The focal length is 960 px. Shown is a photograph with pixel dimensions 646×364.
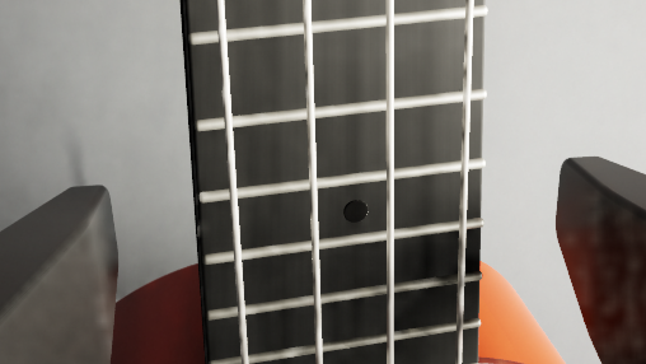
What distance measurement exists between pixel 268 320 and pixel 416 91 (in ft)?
0.100

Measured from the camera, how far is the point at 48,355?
3.31 inches

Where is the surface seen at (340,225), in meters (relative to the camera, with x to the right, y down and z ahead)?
(0.002, 0.005, 0.102)

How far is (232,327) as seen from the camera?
0.105 metres

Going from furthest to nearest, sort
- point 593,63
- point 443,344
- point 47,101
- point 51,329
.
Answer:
point 593,63 → point 47,101 → point 443,344 → point 51,329

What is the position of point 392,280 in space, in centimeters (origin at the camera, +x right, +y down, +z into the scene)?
(0.7, 1.0, 10.2)

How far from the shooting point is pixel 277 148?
9.6 cm

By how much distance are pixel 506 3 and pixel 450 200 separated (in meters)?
0.097

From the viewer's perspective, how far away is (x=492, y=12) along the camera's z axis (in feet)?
0.620

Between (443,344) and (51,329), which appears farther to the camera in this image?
(443,344)

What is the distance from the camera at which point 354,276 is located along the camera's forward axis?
0.346ft

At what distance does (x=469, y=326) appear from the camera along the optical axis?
11.2 cm

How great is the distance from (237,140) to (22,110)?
93 millimetres

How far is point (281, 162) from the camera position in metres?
0.097

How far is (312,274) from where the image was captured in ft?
0.341

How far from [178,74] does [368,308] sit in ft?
0.279

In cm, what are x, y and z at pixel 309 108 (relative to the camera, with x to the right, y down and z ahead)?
(-0.1, -0.7, 9.0)

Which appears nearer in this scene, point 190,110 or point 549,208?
point 190,110

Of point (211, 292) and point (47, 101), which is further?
point (47, 101)

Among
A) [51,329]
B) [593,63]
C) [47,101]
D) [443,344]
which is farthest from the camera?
[593,63]

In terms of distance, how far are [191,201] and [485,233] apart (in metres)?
0.060

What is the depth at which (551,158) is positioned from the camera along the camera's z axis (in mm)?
198
